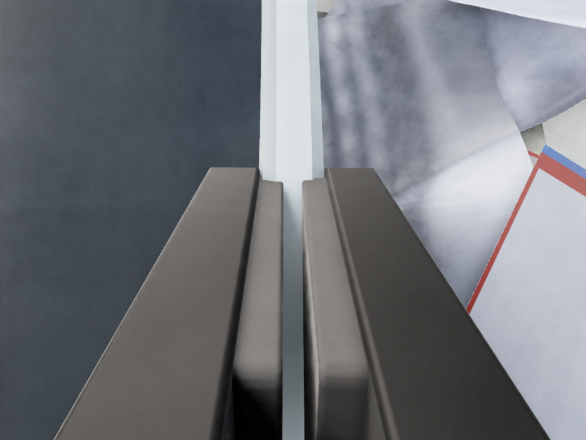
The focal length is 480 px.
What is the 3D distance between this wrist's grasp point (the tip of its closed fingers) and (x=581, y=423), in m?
0.068

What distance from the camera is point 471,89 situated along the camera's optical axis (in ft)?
0.440

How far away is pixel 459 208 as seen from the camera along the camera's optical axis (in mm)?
104

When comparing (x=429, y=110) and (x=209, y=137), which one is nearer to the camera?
(x=429, y=110)

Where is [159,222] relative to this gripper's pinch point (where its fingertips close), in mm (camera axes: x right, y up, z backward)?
(-46, 5, -97)

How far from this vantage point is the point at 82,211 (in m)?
0.163

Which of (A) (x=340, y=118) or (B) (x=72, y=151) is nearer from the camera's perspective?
(A) (x=340, y=118)

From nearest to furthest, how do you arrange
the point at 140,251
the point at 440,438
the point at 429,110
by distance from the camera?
the point at 440,438 < the point at 429,110 < the point at 140,251

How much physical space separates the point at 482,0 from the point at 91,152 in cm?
13.6

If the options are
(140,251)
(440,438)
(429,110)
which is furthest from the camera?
(140,251)

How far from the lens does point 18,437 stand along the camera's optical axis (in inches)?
5.42

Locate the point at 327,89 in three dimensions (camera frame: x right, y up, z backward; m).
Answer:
(0.011, 0.041, -0.150)

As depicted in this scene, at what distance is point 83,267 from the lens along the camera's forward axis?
156 millimetres

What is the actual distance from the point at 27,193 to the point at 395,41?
13.1 cm

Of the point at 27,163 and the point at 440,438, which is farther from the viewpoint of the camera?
the point at 27,163

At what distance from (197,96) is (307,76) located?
12.7cm

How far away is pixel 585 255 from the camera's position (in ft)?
0.311

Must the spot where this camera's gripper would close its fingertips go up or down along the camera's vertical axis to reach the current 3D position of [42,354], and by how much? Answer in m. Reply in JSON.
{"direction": "down", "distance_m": 0.035}

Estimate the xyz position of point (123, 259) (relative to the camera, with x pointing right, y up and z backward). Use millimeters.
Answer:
(-56, -13, -159)

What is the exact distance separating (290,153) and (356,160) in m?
0.083

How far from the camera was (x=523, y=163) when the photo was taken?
0.106 meters

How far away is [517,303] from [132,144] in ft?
0.451

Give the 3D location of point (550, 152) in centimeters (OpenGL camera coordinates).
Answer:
(5.2, 1.4, -9.7)

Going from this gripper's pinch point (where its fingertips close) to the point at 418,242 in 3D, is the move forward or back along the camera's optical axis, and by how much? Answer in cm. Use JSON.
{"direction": "back", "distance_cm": 2.4}

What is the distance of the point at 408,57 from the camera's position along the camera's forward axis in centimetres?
14.2

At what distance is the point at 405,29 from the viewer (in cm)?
14.2

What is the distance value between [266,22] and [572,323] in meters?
0.080
